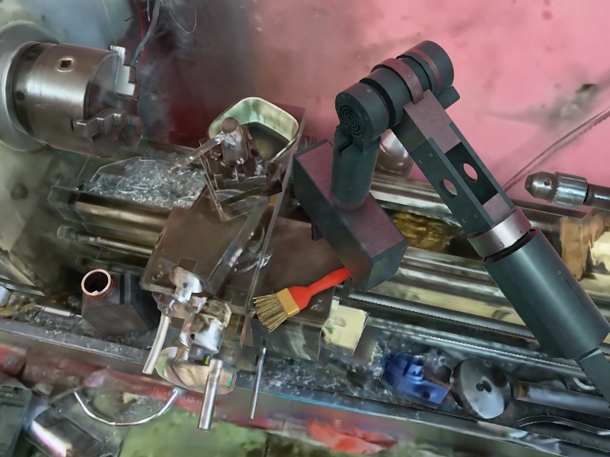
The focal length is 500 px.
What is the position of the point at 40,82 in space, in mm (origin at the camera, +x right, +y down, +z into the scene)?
(-325, -179, 619)

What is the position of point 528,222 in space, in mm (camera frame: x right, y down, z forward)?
(176, -5, 398)

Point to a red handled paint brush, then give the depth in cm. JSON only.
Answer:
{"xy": [274, 315], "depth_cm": 66.6}

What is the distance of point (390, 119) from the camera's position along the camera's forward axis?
1.323ft

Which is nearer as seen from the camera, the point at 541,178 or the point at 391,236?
the point at 391,236

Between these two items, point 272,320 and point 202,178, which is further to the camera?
point 202,178

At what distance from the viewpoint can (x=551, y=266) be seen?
38.6 cm

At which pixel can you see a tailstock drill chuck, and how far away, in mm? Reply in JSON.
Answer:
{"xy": [569, 197], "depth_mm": 606}

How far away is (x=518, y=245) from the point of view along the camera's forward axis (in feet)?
1.322

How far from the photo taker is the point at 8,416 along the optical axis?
4.035ft

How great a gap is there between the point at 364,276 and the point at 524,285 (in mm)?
172

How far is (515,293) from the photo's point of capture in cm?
39.9

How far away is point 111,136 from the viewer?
0.688 m

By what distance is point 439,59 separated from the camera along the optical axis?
0.402m

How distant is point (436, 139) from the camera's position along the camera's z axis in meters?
0.395

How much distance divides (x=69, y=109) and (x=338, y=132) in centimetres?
37.5

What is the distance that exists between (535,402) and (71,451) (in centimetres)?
104.5

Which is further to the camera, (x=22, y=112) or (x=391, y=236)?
(x=22, y=112)

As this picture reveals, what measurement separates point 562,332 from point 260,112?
0.521 meters
